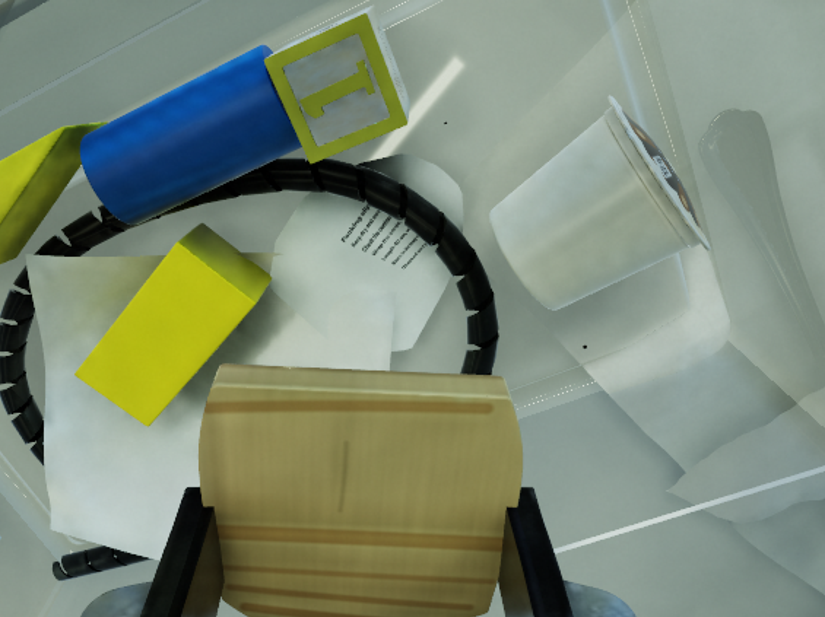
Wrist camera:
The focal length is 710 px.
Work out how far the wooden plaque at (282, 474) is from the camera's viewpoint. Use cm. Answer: ~13.9 centimeters
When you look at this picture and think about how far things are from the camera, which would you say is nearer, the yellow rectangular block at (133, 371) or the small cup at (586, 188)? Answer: the small cup
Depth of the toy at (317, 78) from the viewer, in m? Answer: ~0.183 meters
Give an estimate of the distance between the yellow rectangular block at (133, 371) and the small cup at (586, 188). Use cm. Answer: ~14.8 centimeters
